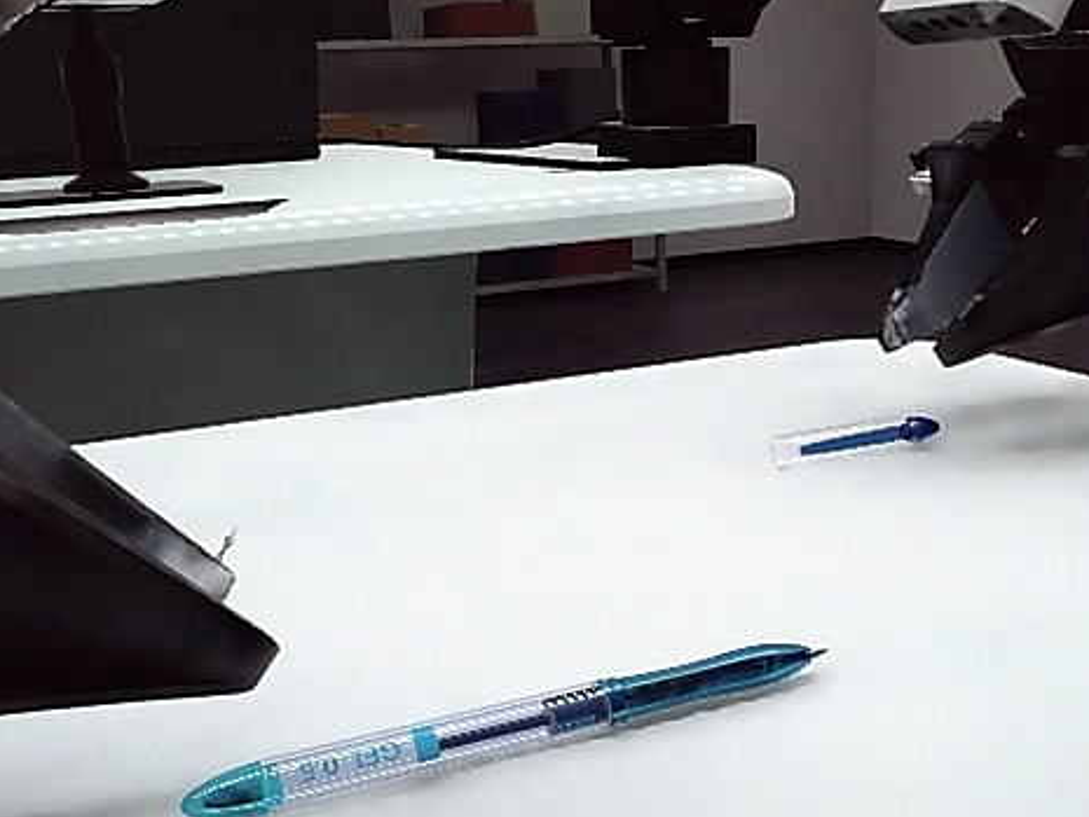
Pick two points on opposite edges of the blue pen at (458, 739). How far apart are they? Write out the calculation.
Actual span ~ 13.7 cm
Endpoints: (180, 809), (822, 648)
Apparent span = sqrt((822 - 180)**2 + (809 - 648)**2) = 662 px
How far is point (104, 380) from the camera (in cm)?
70.8
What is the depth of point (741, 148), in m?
0.74
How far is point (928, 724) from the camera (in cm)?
27.4
